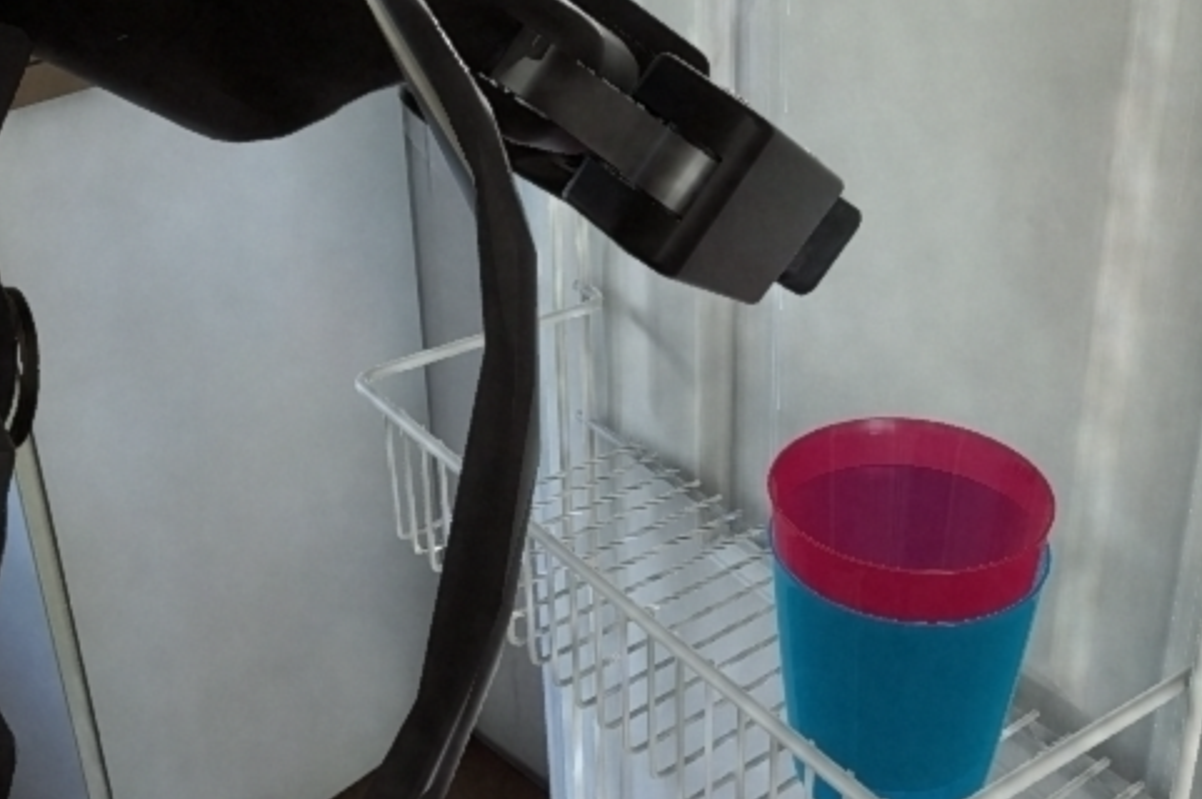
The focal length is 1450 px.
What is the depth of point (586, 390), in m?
0.63
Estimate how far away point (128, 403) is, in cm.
116.2
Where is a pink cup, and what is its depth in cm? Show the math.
Position in the image: (850, 543)
Opposite edges: (770, 502), (1046, 537)
Span in pixels = √((1046 - 770)² + (537 - 502)²) = 278 px
Real span ≈ 7.6 cm
Depth = focal length × real span / span in pixels = 1450 × 7.6 / 278 = 39.6 cm
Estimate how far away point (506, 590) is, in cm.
10.8
